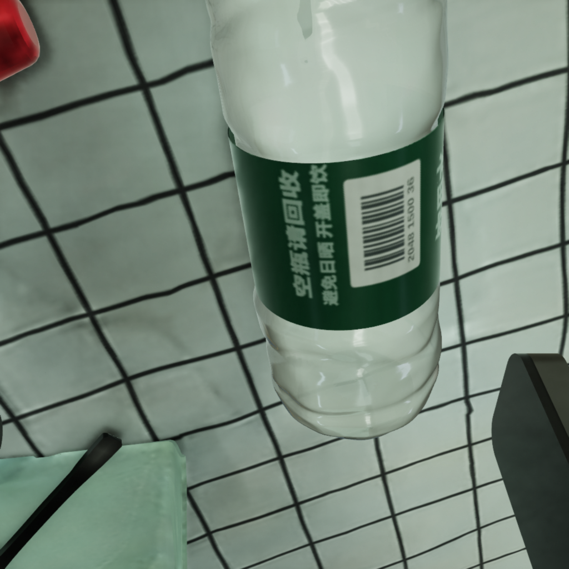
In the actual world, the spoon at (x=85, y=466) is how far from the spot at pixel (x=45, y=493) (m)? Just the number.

0.03

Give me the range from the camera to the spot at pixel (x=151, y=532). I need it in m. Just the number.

0.31

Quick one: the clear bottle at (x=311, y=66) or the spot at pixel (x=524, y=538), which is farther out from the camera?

clear bottle at (x=311, y=66)

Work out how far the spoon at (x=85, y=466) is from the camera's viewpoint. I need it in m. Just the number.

0.27

